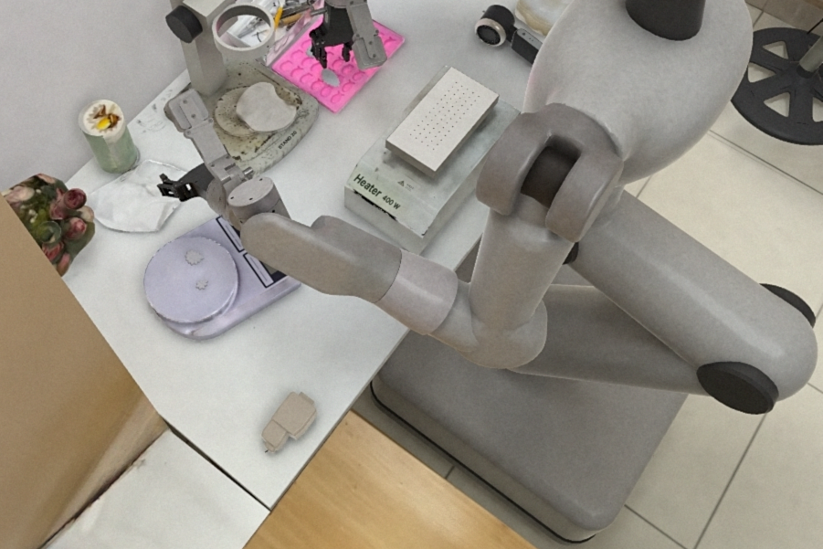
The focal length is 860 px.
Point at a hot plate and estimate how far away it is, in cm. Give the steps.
Location: (430, 182)
Edges: (376, 229), (482, 85)
Apparent span = sqrt((482 - 376)^2 + (229 - 85)^2) = 179 px
True span: about 27.6 cm
Depth = focal length * true span / apparent span = 860 * 27.6 / 179 = 132.6 cm
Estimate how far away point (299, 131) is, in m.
1.437
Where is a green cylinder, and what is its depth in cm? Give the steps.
Location: (101, 141)
Edges: (89, 146), (127, 127)
Apparent span = sqrt((127 - 89)^2 + (146 - 127)^2) = 42 px
True span: about 6.6 cm
Depth = focal length * true span / apparent span = 860 * 6.6 / 42 = 135.1 cm
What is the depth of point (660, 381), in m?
1.366
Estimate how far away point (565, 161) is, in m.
0.866
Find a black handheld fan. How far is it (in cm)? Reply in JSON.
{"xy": [490, 32], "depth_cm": 151.7}
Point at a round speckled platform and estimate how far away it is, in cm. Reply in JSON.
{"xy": [230, 100], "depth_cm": 146.1}
